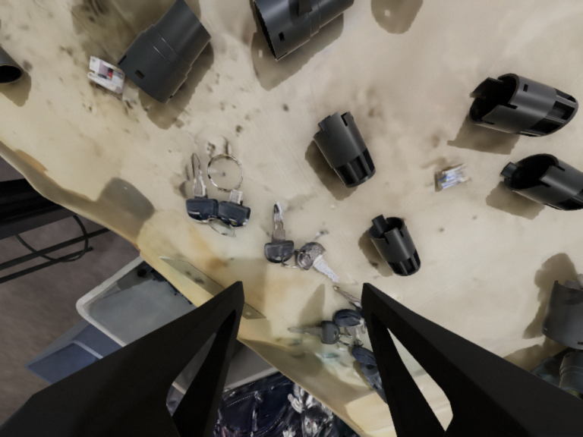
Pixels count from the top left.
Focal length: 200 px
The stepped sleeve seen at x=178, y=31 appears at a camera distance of 9 cm.
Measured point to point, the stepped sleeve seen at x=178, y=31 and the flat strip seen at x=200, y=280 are 17 cm apart.
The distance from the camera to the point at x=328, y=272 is 16 cm.
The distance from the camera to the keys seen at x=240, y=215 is 14 cm.
